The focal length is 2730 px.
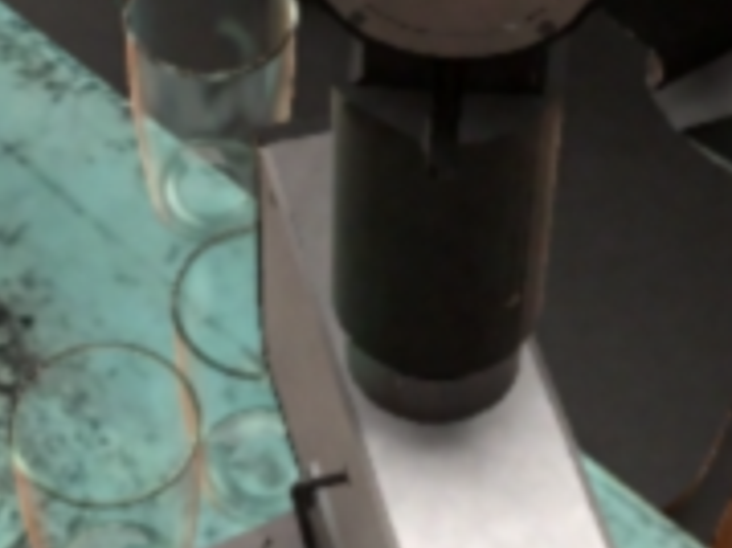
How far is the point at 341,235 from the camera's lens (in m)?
0.536

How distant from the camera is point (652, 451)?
130.4cm

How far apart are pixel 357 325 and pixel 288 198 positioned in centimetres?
6.4

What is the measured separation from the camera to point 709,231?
1.381m

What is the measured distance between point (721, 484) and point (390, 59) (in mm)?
1047

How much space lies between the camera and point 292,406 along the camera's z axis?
64.7 cm

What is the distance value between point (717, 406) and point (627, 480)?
61mm

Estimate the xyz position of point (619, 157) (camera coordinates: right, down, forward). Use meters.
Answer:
(0.129, -0.060, 1.406)

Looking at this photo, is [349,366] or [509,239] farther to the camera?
[349,366]

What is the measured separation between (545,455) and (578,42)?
0.903 m

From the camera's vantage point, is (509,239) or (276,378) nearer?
(509,239)

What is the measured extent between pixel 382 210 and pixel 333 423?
0.087 metres

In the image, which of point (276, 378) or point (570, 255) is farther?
point (570, 255)

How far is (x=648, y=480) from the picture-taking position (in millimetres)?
1295

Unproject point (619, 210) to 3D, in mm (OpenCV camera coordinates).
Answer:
(127, -32, 1387)

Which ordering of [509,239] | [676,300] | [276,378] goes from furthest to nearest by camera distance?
[676,300] → [276,378] → [509,239]

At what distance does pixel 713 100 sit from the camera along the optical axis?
0.549 metres

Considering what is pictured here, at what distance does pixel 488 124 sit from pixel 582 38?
964mm

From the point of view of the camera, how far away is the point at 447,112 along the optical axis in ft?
1.700

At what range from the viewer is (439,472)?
562 mm

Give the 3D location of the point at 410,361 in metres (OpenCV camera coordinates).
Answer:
(0.009, 0.017, 0.548)

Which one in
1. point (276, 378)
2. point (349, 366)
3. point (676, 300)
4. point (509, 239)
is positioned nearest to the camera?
point (509, 239)

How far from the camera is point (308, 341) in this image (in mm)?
601
